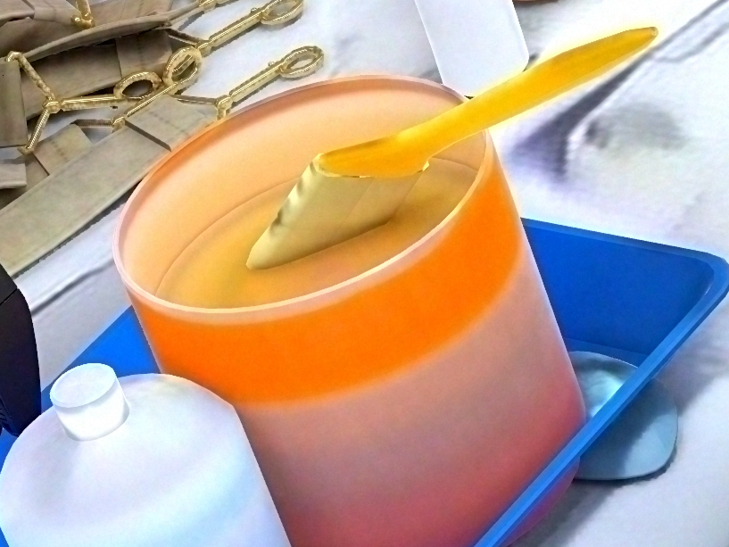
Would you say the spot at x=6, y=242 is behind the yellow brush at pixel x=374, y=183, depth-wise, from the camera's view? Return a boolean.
True

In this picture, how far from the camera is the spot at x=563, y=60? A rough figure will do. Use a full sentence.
Along the camera's viewing axis, the spot at x=563, y=60 is 1.4 m out.

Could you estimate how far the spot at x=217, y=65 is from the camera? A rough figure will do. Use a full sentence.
Relative to the camera, the spot at x=217, y=65 sits at a depth of 1.8 m.

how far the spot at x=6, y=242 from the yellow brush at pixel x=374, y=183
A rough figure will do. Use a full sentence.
A string stretched from the spot at x=6, y=242 to the yellow brush at pixel x=374, y=183 would measure 0.3 m.

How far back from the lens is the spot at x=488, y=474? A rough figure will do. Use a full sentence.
The camera is separated from the spot at x=488, y=474 by 1.4 m.

